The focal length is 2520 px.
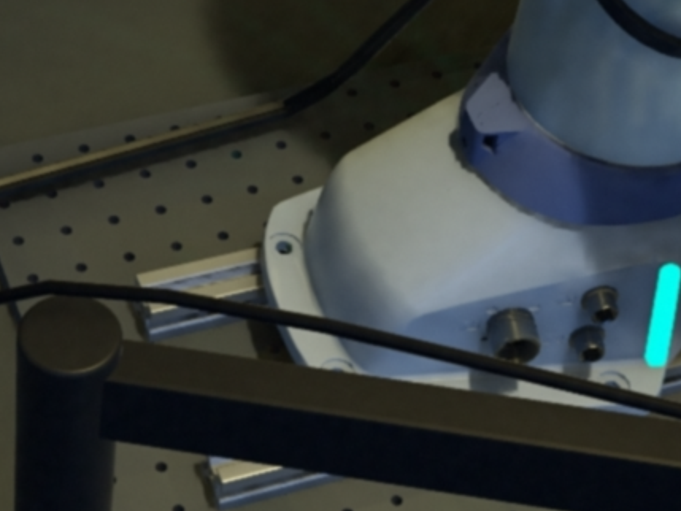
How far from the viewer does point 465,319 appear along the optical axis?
1.166 metres

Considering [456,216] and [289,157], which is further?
[289,157]

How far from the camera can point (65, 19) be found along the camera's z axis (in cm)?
139.9

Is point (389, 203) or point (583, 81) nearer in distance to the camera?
point (583, 81)

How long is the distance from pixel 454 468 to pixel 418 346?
0.179ft

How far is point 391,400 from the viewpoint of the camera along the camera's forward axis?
0.744 meters

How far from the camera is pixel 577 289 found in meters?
1.163

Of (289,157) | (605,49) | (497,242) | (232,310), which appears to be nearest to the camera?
(232,310)

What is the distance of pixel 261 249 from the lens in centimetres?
124.4

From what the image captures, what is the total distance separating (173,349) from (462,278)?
405 mm

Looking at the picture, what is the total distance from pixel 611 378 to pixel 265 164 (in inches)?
9.20

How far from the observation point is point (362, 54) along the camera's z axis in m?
1.268

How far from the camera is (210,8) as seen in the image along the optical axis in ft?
4.648

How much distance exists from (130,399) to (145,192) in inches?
21.90

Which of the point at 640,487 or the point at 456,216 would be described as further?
the point at 456,216

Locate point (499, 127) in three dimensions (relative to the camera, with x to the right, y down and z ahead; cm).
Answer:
(7.2, -5.8, 113.4)

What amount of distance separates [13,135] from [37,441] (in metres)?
0.583

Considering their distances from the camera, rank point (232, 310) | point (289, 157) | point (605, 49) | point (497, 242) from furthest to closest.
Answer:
point (289, 157), point (497, 242), point (605, 49), point (232, 310)

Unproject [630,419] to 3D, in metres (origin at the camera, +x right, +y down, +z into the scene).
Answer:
(0.085, 0.048, 0.734)

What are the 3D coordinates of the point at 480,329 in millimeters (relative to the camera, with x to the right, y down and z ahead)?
(65, 34, 1174)

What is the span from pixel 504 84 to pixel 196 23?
312 mm

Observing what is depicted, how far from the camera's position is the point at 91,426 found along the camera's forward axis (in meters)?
0.769

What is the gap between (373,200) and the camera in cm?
118.0
